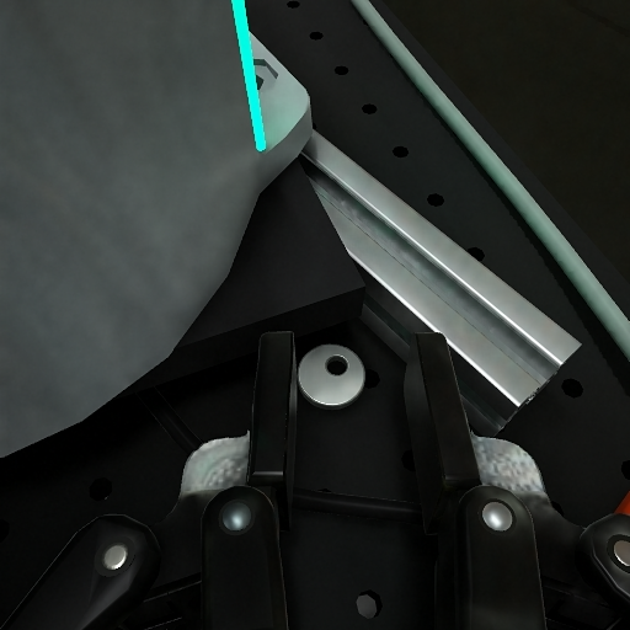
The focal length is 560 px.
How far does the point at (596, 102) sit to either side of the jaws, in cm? Best guess: 11.1 cm to the right.
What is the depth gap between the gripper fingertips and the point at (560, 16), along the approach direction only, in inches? I'd say 8.1 in.
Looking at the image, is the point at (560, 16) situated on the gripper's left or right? From what I can see, right.
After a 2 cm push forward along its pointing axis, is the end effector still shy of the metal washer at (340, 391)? No.
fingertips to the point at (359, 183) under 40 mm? No.
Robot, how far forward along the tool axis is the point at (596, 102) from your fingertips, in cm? It's 14.7 cm.
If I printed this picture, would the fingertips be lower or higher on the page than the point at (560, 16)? In the picture, the fingertips appear lower than the point at (560, 16).
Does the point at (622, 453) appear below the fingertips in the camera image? Yes.
